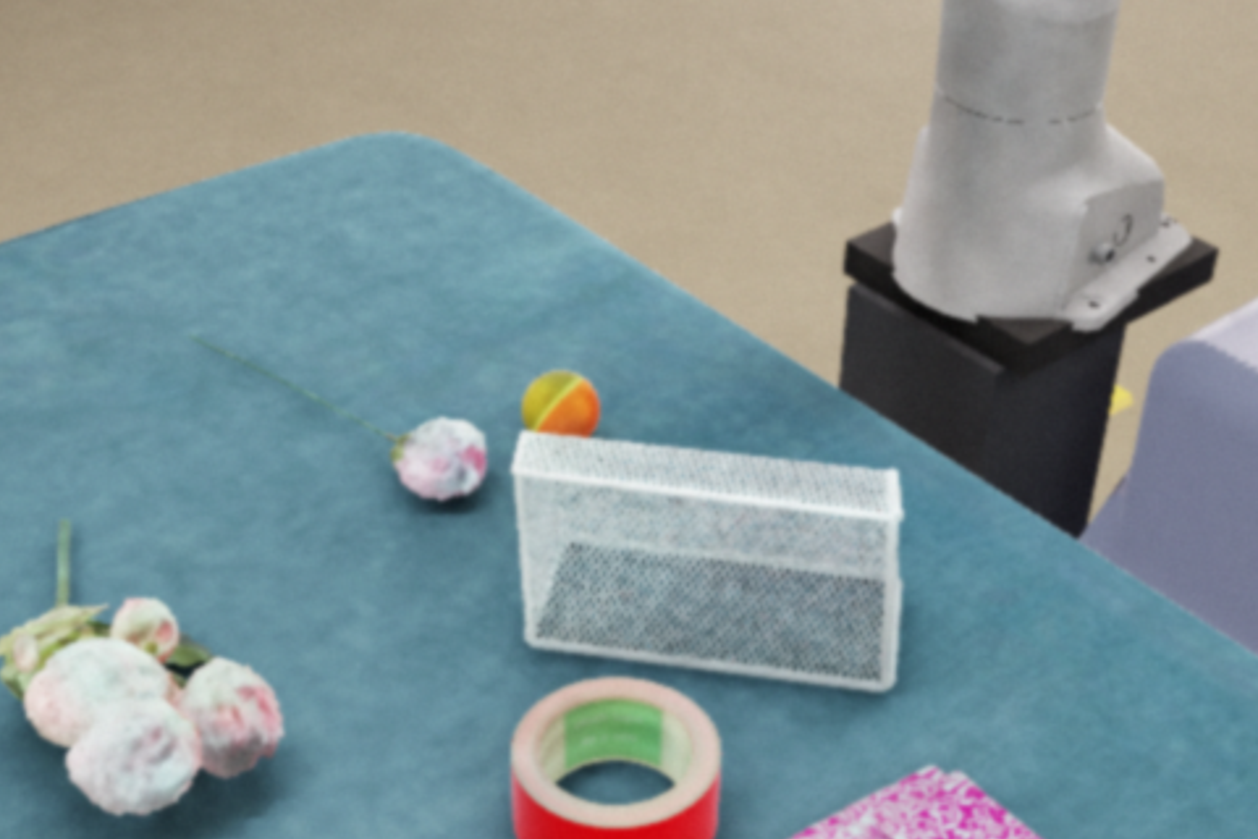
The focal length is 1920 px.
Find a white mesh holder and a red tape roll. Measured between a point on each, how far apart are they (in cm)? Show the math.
White mesh holder: pixel (549, 449), depth ~ 101.0 cm
Red tape roll: pixel (680, 751), depth ~ 94.7 cm
Offset in the image plane ~ 16.4 cm
Depth offset = 101.0 - 94.7 = 6.3 cm
Distance = sqrt(offset in the image plane**2 + depth offset**2) = sqrt(16.4**2 + 6.3**2) = 17.6 cm
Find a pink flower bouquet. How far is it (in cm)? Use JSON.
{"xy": [74, 677], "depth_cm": 87.6}
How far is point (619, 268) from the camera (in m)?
1.365
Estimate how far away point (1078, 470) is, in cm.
141.5
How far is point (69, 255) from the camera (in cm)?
135.9
